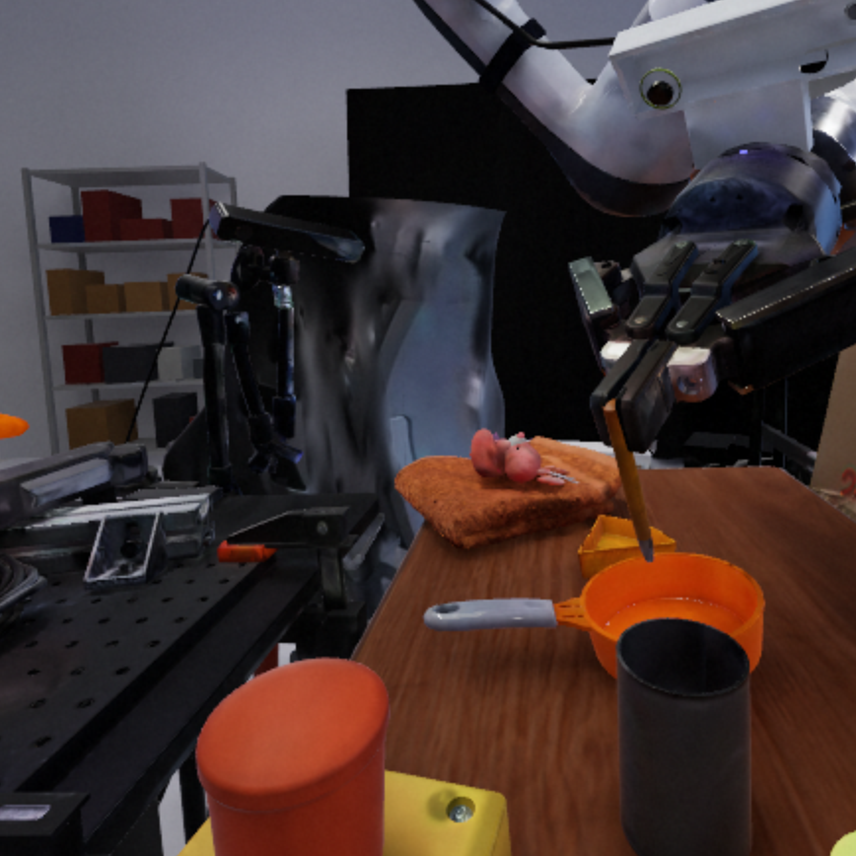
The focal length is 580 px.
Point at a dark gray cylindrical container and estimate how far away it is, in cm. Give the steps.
Position in the image: (687, 711)
Edges: (619, 752), (751, 749)
Size in the image = √((751 - 619)² + (752 - 749)²) = 132 px
True size ≈ 4.1 cm
Distance from the camera = focal length × true size / size in the image = 580 × 4.1 / 132 = 18.0 cm
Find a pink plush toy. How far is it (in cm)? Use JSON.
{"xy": [525, 464], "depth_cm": 49.1}
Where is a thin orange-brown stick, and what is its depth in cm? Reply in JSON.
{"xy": [634, 501], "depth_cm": 20.2}
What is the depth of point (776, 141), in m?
0.27
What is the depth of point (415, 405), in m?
0.94
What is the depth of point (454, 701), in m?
0.27
